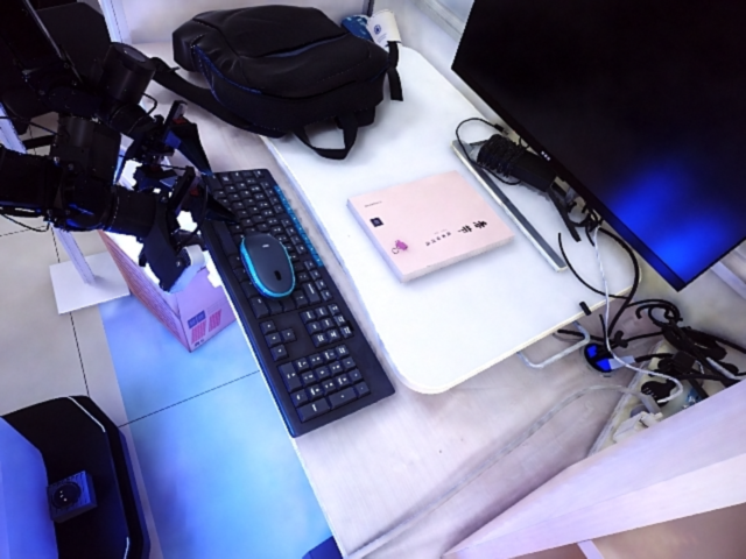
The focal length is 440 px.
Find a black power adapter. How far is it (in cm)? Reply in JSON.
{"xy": [507, 162], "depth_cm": 76.8}
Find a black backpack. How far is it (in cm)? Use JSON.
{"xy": [303, 85], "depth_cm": 75.2}
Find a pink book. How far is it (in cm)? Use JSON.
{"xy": [456, 220], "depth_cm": 67.7}
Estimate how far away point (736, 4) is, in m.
0.447
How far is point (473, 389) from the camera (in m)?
0.601
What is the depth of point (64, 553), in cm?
89.5
